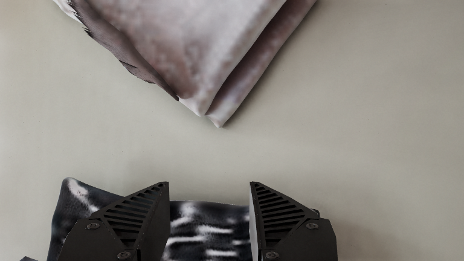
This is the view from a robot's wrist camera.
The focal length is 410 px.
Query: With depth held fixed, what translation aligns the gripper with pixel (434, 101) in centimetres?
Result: right 15.3 cm, then up 3.9 cm
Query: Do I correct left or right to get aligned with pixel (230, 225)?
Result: right
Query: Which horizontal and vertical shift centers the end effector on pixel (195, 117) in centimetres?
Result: left 1.9 cm, then up 1.9 cm
